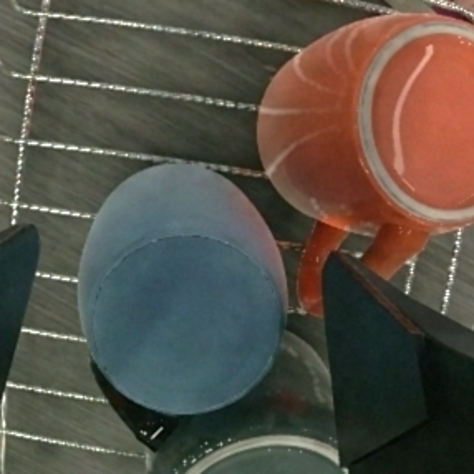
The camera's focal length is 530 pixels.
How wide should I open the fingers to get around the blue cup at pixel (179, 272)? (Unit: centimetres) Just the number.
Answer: 5.6
